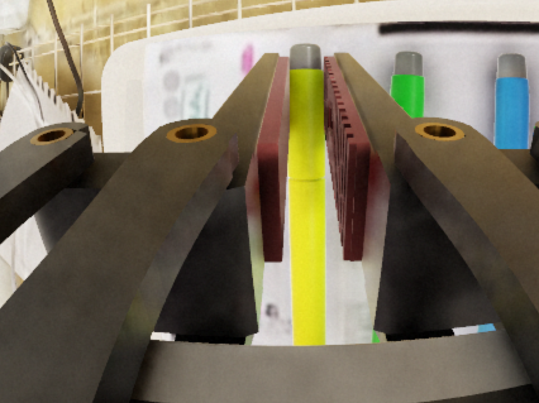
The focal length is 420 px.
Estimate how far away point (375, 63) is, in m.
0.15
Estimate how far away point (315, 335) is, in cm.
13.1
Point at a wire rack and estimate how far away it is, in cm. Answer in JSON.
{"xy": [111, 43], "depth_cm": 26.9}
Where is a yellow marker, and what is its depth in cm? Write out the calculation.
Location: (300, 192)
Endpoints: (289, 261), (326, 260)
Apparent size = √((326 − 289)² + (261 − 260)²) = 37 px
True size ≈ 1.1 cm
Distance from the camera = focal length × true size / apparent size = 420 × 1.1 / 37 = 12.5 cm
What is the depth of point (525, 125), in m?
0.12
